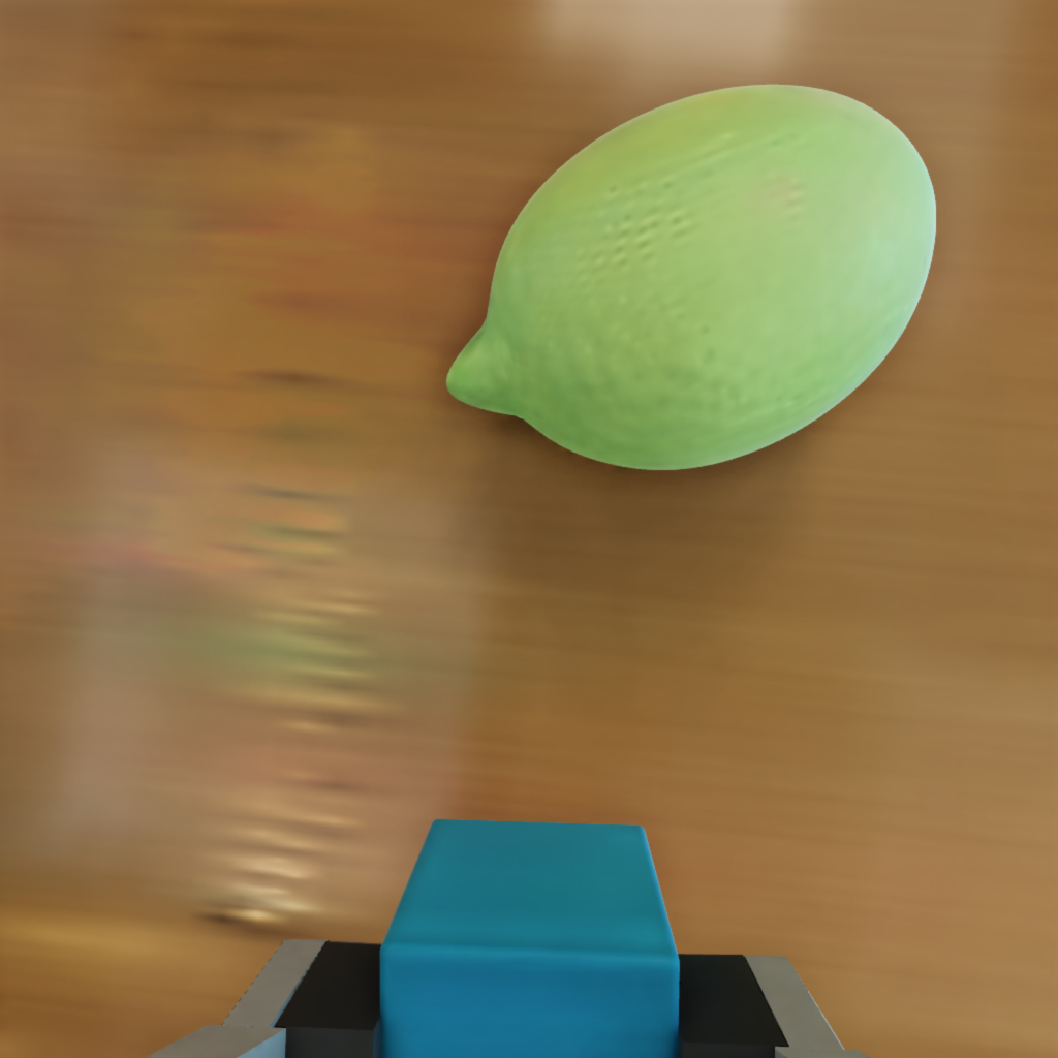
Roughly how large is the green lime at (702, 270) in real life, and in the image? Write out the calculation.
True span ≈ 4.6 cm
Endpoints: (534, 194), (887, 354)
Apparent span = √((887 - 534)² + (354 - 194)²) = 388 px
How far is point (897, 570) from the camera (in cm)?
11.4
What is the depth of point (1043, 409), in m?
0.112
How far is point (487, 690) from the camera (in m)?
0.118
